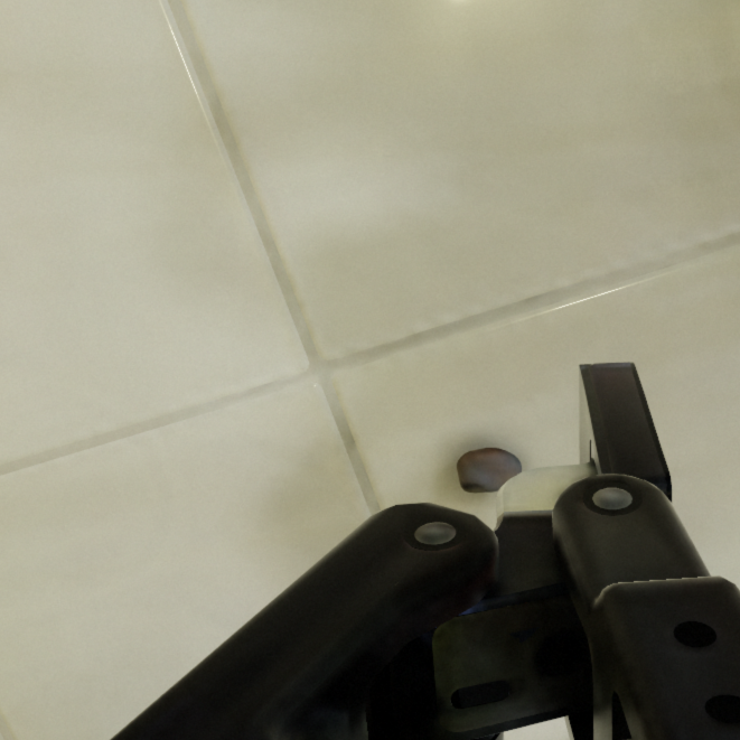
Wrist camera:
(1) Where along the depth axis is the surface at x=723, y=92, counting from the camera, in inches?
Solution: 9.4 inches
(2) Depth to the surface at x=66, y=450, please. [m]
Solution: 0.281 metres
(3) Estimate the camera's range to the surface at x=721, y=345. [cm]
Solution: 25.9 centimetres
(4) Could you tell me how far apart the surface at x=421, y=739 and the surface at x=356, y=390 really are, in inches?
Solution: 5.9 inches
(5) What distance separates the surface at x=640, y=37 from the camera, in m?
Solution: 0.237 metres
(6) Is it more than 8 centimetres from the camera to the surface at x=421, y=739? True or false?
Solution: True
